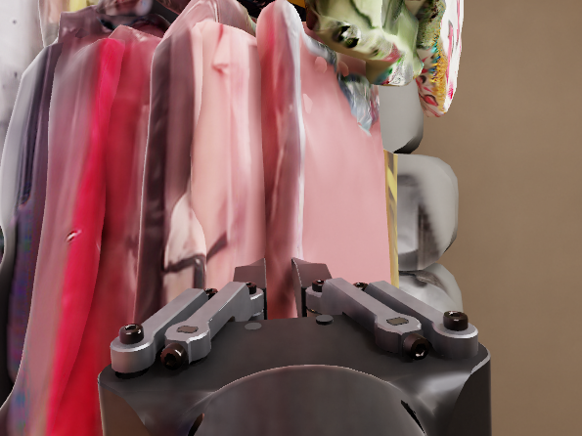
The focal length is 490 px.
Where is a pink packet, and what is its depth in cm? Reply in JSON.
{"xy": [223, 194], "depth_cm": 21.5}
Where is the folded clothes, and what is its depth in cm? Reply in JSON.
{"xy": [173, 232], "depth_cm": 21.1}
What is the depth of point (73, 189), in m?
0.24
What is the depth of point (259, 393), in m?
0.08
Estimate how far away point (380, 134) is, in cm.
41.4
